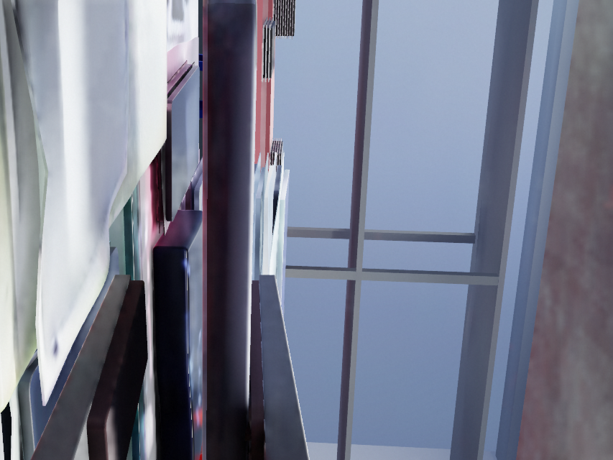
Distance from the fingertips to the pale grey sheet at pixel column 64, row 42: 25.2 centimetres.
